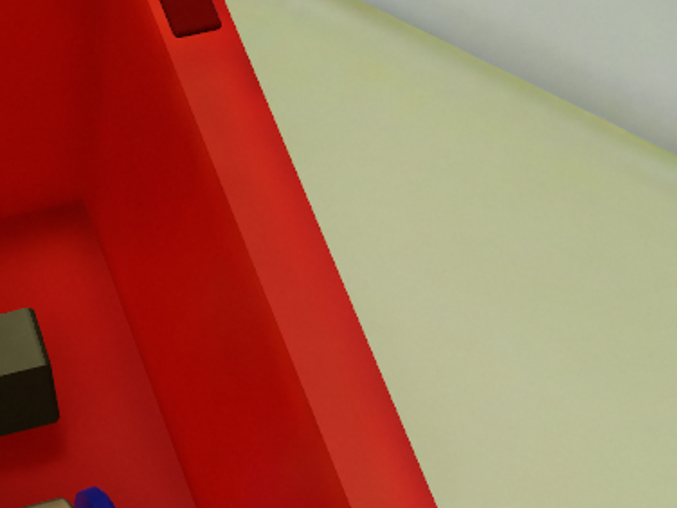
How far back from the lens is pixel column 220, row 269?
29.0cm
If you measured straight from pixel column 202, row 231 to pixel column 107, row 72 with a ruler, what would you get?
3.8cm
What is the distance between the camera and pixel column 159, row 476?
33.4cm
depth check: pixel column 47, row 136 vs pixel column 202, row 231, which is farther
Pixel column 47, row 136
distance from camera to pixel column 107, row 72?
32.3cm
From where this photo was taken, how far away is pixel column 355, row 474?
26.3cm
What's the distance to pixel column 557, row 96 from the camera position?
39.2cm
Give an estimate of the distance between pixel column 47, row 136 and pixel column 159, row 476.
4.9cm
